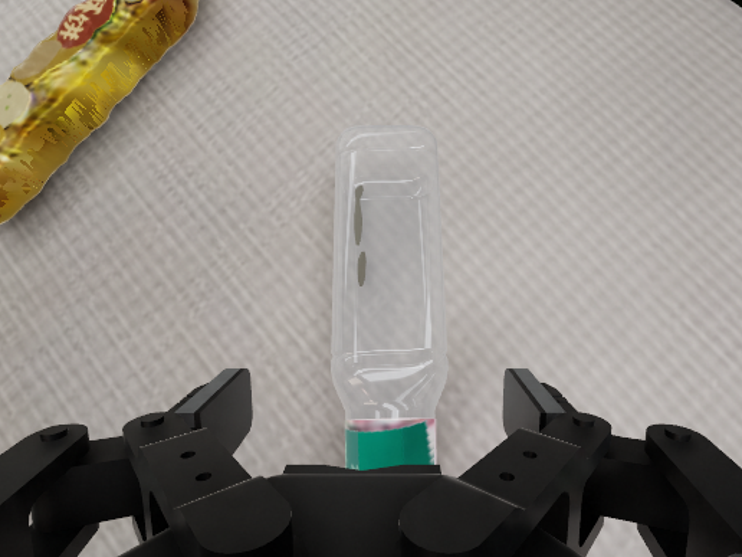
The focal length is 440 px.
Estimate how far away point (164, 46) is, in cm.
30.1
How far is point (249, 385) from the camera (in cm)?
14.7
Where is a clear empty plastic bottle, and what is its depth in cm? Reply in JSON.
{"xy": [387, 259], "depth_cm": 20.8}
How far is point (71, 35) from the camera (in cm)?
27.2
